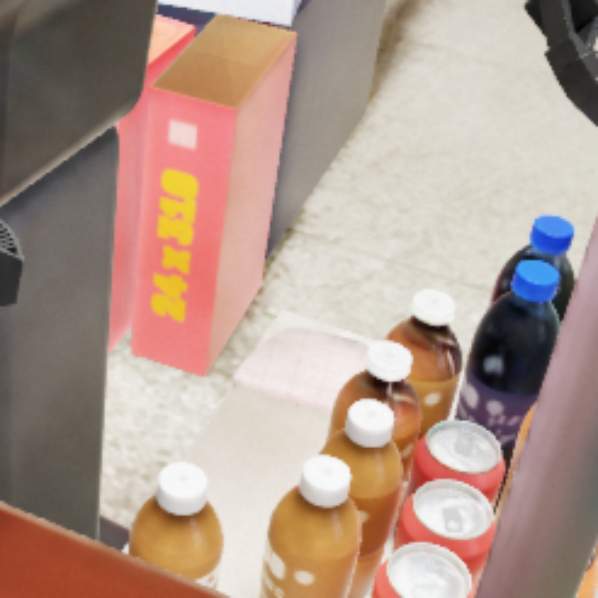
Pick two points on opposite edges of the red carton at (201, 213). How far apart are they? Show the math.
Actual size: about 52.7 cm
Endpoints: (179, 369), (229, 17)
Size in pixels = sqrt((229 - 179)^2 + (369 - 17)^2) = 356 px
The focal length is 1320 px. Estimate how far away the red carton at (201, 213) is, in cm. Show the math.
Distance = focal length * actual size / size in pixels = 1320 * 52.7 / 356 = 195.4 cm
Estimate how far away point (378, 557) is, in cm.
94.6
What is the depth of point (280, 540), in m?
0.857
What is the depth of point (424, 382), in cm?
100.7
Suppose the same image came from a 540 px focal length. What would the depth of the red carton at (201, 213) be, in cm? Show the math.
Distance = focal length * actual size / size in pixels = 540 * 52.7 / 356 = 79.9 cm
